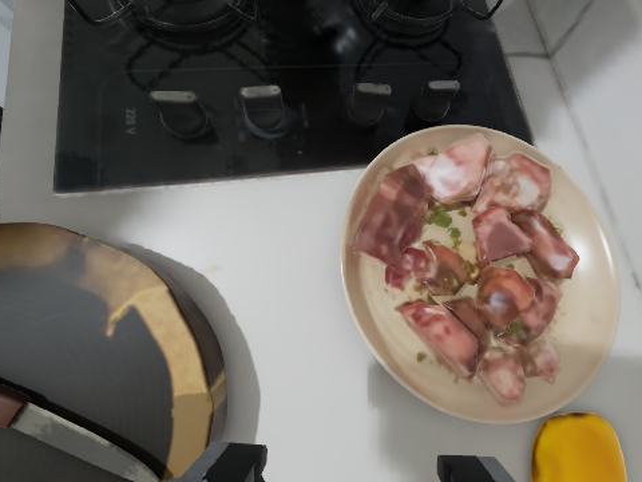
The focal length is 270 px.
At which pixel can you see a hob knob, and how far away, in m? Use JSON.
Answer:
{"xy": [186, 122], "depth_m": 0.255}

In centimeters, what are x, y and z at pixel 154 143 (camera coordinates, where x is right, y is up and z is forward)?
(-15.0, 8.9, 26.5)

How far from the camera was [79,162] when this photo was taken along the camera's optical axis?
0.846 feet

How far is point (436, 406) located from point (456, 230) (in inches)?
5.87

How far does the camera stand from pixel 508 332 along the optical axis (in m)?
0.210

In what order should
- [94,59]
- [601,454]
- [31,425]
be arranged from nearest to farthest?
[31,425]
[601,454]
[94,59]

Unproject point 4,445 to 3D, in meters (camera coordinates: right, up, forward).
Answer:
(-0.189, -0.124, 0.183)

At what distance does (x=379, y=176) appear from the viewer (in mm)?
241

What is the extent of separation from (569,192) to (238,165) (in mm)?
320

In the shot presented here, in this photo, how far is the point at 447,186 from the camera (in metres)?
0.238

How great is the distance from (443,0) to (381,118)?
177 mm

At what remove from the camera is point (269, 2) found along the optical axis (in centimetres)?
31.0

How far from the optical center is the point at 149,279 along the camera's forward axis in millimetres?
207

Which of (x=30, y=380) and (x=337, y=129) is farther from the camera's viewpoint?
(x=337, y=129)

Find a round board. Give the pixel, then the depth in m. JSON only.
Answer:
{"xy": [122, 366], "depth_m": 0.194}

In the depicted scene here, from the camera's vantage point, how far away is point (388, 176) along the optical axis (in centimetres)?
22.4

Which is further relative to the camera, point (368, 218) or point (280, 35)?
point (280, 35)

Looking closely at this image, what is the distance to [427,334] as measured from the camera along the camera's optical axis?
0.670 feet

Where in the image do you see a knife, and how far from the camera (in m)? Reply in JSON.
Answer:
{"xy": [3, 402], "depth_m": 0.178}
